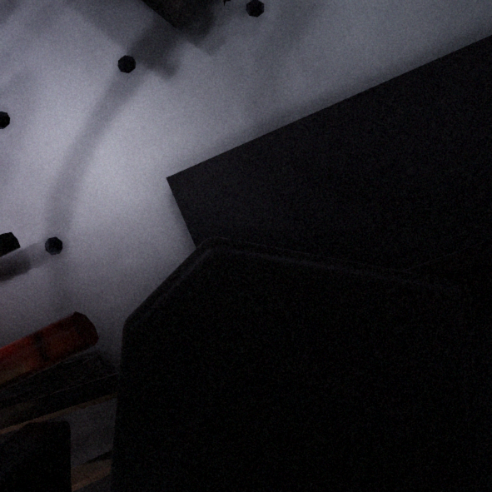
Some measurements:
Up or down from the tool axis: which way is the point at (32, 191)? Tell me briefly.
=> You'd move up.
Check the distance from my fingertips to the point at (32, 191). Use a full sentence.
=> From the end effector fingertips to the point at (32, 191) it is 3.9 inches.
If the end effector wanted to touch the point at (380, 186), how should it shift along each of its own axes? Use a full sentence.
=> Shift 1.0 inches to the right, 2.3 inches up and 0.8 inches forward.
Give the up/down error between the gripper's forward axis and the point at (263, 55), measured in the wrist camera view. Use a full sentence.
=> Relative to where the jaws point in the wrist view, the point at (263, 55) is 3.8 inches up.
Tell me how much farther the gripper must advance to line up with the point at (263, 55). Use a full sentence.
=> Ignoring sideways offset, the point at (263, 55) is ahead of the fingertips along the gripper's pointing direction by 1.3 inches.
